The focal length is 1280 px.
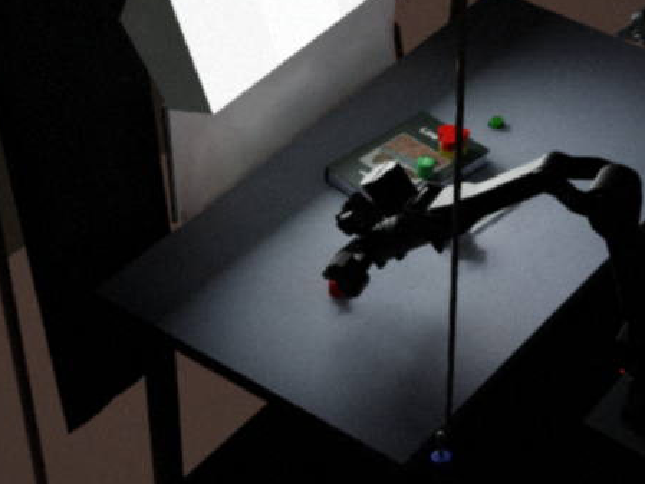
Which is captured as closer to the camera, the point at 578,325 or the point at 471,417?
the point at 471,417

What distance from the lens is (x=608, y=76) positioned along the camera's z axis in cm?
251.5

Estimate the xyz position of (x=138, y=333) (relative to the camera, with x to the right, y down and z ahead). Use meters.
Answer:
(-0.320, 0.160, 2.235)

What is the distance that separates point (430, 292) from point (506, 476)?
0.821 metres

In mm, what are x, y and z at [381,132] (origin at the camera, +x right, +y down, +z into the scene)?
(108, -200, 2354)

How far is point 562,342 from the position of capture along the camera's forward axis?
3015mm

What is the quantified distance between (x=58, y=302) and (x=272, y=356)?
1.207 feet

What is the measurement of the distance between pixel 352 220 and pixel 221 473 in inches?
39.75

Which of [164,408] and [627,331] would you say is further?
[164,408]

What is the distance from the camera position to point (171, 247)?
2100mm

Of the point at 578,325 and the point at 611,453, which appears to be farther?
the point at 578,325

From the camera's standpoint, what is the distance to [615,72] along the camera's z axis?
252.7 centimetres

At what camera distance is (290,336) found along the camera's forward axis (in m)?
1.956

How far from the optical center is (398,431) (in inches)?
71.71

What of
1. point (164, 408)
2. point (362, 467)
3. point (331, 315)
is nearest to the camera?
point (331, 315)

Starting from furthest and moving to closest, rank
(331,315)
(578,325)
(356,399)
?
(578,325) > (331,315) > (356,399)

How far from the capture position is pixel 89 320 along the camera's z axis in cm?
211.4

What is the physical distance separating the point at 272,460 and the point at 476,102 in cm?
87.9

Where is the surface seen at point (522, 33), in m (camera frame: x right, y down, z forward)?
(0.408, -0.425, 2.624)

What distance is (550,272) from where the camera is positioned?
2083mm

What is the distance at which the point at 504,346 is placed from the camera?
1.954 meters

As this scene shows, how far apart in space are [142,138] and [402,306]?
0.492 meters

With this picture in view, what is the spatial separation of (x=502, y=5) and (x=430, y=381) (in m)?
1.097
